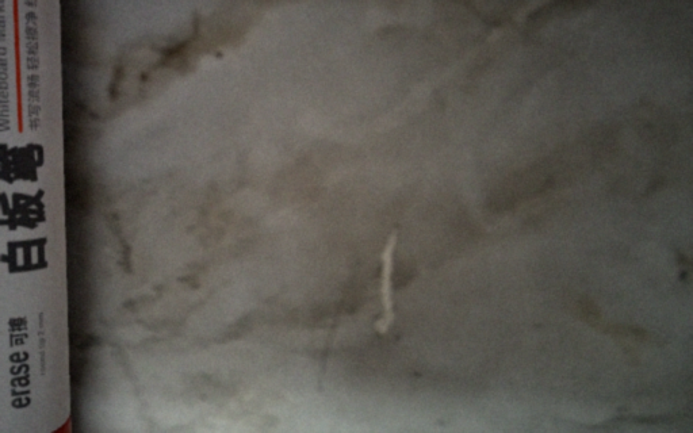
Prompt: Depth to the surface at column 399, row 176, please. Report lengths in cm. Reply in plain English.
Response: Looks like 11.3 cm.

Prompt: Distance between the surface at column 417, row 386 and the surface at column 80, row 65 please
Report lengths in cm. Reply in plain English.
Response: My estimate is 7.8 cm.

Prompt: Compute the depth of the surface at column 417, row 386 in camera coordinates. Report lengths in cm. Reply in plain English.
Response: Estimated at 12.1 cm.

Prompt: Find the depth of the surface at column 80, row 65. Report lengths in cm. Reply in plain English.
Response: It's roughly 10.8 cm from the lens.

